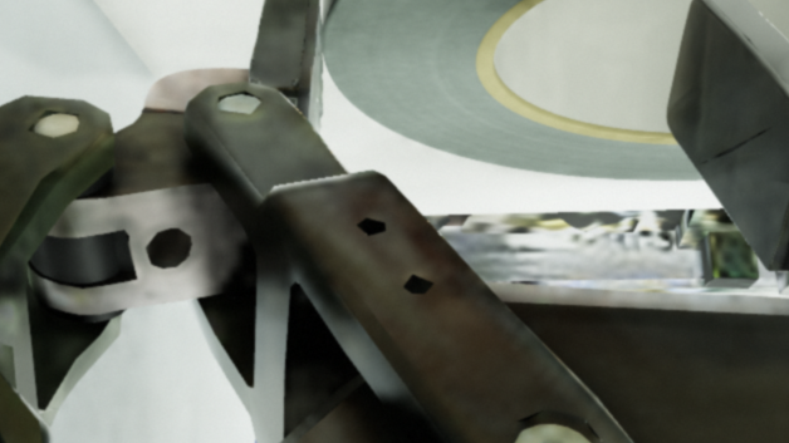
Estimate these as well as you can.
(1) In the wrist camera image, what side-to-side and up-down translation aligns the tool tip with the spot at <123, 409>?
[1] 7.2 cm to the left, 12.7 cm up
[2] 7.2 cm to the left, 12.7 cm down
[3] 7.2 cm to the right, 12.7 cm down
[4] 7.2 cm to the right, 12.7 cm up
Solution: [2] 7.2 cm to the left, 12.7 cm down
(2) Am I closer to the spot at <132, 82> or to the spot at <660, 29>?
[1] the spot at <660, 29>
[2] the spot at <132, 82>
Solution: [1] the spot at <660, 29>
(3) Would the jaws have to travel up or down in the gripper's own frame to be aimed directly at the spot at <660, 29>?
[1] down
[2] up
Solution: [1] down
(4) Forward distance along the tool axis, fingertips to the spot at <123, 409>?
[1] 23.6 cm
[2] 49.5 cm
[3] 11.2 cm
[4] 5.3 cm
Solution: [4] 5.3 cm
